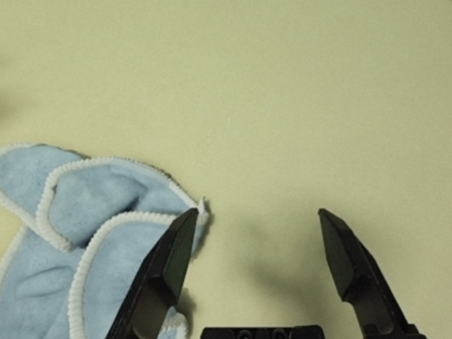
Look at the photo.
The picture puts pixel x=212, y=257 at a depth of 0.203 m.
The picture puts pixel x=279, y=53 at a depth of 0.277 m.
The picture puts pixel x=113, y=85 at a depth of 0.270 m.
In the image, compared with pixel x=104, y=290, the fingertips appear higher.
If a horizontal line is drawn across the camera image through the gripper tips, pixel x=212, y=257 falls below it.
